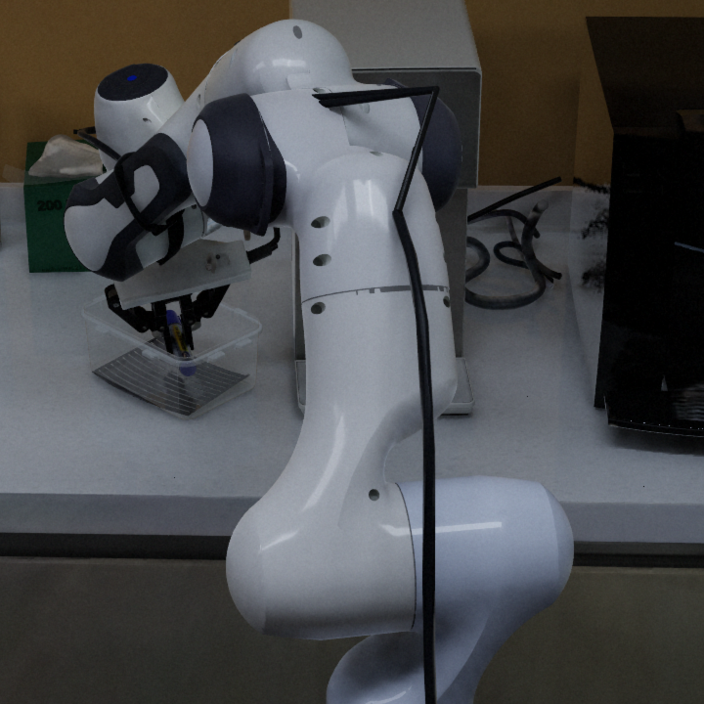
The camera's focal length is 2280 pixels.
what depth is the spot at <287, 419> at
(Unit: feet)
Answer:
8 feet
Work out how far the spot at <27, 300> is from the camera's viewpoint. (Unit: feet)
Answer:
8 feet
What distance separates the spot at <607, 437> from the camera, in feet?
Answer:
8 feet
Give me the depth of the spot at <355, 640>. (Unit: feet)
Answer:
8 feet
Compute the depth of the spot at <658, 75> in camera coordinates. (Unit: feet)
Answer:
8 feet
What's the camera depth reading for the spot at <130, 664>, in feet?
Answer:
8 feet
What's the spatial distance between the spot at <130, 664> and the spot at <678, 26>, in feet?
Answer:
3 feet
